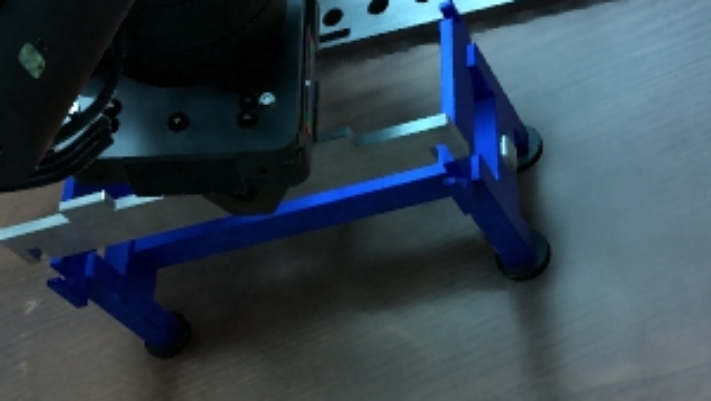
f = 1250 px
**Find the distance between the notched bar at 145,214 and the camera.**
45.4cm

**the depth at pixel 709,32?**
50.8cm

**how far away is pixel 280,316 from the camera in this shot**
53.0cm

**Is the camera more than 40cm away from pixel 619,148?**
yes

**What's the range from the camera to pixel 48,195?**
63.7cm

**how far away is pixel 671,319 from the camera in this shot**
44.8cm

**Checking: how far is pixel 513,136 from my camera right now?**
49.2cm

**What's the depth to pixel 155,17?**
32.5cm

